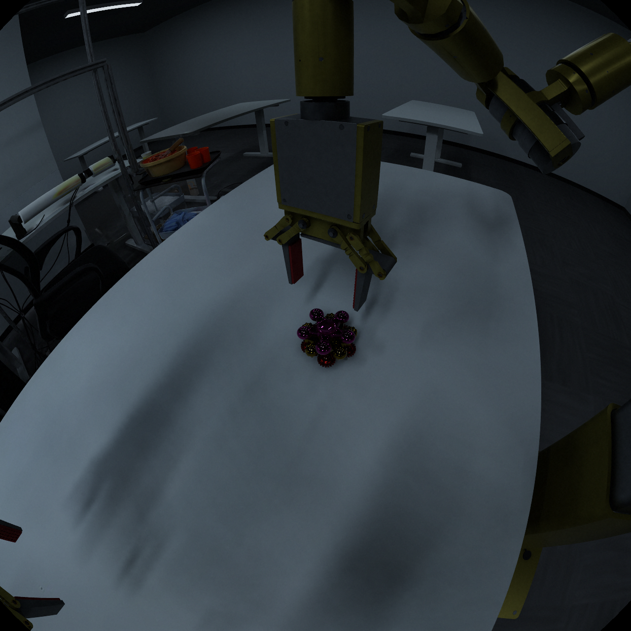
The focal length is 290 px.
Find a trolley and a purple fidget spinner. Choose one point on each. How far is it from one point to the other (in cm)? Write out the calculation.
Trolley: pixel (161, 234), depth: about 141.3 cm
Purple fidget spinner: pixel (319, 331), depth: about 36.7 cm
Offset across the image: about 96.5 cm
Depth offset = 141.3 - 36.7 = 104.6 cm
Straight-line distance = sqrt(offset across the image^2 + depth offset^2) = sqrt(96.5^2 + 104.6^2) = 142.3 cm
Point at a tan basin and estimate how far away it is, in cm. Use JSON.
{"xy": [175, 162], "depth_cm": 119.4}
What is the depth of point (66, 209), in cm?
109.6
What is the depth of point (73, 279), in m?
0.80
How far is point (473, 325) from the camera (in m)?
0.41
